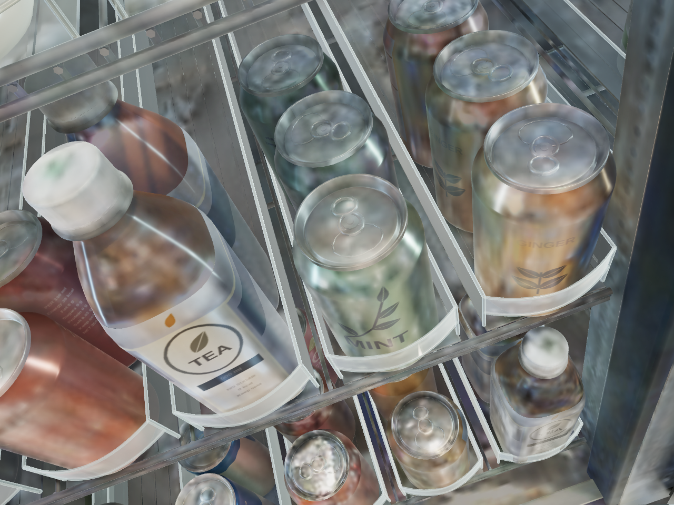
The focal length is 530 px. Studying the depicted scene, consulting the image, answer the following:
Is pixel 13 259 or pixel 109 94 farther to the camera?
pixel 13 259

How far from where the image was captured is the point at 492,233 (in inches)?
10.57

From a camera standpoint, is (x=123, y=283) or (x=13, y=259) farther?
(x=13, y=259)

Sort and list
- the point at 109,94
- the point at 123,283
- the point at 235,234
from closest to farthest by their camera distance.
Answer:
the point at 123,283
the point at 109,94
the point at 235,234

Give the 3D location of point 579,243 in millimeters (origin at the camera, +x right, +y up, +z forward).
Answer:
(118, 4, 258)

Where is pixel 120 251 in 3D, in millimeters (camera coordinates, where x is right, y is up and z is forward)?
(-81, 0, 199)

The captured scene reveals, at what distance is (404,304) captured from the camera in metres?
0.261

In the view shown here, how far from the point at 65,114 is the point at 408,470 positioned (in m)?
0.372

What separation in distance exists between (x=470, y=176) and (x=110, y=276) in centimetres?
20.5

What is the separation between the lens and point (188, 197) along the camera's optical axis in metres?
0.259

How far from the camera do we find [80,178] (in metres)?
0.179

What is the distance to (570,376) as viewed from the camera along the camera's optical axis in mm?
379

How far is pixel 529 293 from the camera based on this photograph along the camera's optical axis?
29.6 centimetres

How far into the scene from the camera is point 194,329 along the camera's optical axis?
0.757ft

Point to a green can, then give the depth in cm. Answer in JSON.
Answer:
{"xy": [346, 224], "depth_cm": 24.9}

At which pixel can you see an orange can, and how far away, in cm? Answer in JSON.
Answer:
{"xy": [561, 190], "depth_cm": 23.0}

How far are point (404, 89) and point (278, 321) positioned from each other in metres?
0.170

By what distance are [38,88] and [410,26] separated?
0.679 feet

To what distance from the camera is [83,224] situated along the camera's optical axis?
0.608 feet
